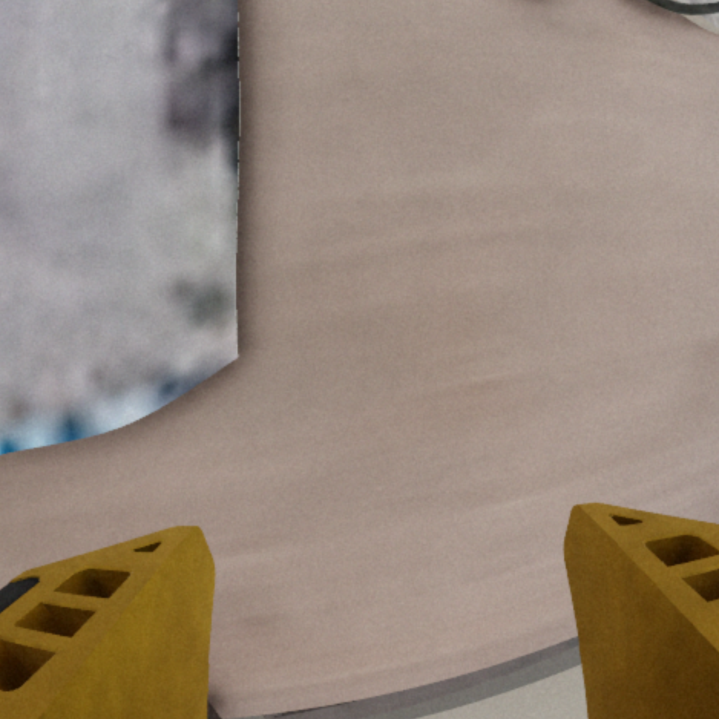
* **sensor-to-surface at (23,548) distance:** 200 mm
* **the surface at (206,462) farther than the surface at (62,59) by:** 79 mm
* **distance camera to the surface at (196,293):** 160 mm
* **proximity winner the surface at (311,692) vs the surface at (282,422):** The surface at (282,422)
